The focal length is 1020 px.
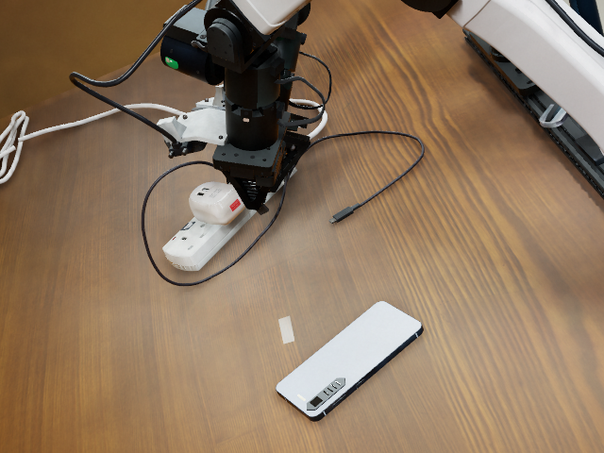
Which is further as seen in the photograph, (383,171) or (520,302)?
(383,171)

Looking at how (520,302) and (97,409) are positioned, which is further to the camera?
(97,409)

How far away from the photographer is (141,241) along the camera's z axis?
133.0 centimetres

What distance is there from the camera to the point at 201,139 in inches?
43.51

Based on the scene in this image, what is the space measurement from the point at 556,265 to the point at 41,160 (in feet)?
3.004

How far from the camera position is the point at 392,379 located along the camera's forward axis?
38.20 inches

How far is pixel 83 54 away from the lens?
1788 mm

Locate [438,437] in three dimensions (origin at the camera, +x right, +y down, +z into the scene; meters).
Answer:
(0.119, 0.185, 0.895)

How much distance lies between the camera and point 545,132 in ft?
3.913

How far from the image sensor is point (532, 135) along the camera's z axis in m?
1.202

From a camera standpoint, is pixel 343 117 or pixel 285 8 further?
pixel 343 117

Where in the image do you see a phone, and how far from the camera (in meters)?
(337, 361), 1.005 meters

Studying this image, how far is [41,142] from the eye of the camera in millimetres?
1682

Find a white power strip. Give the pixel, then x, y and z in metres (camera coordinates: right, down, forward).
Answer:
[213,237], at (-0.106, 0.013, 1.233)

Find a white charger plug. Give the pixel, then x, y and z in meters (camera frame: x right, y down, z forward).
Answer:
(225, 201), at (-0.092, -0.030, 1.222)

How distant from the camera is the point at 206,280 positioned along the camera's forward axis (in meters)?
1.203

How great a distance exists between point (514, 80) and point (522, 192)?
7.07 inches

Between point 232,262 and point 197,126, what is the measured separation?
18.0cm

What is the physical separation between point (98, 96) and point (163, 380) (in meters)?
0.305

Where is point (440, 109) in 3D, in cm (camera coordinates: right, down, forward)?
(17.9, -15.1, 132.1)
